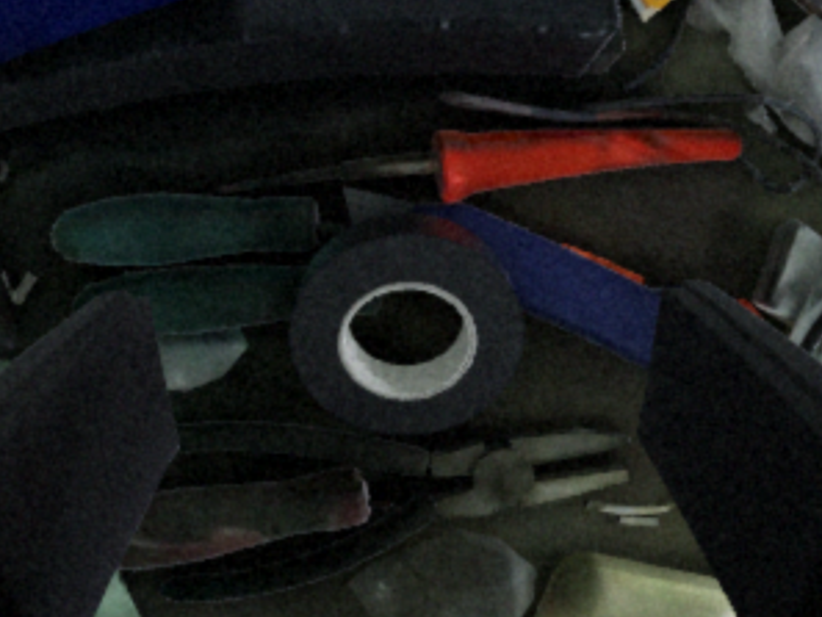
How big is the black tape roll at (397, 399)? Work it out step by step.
Real size: about 7.7 cm
Edge pixels: (291, 323), (523, 323)
Size in the image = 523 - 291 = 232 px
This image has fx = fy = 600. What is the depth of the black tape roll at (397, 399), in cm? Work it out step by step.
Distance = focal length * real size / size in the image = 600 * 7.7 / 232 = 19.9 cm
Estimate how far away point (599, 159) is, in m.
0.21
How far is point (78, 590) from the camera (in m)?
0.05
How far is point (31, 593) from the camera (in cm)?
4.1
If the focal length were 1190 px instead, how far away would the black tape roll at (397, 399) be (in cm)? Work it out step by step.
Distance = focal length * real size / size in the image = 1190 * 7.7 / 232 = 39.5 cm
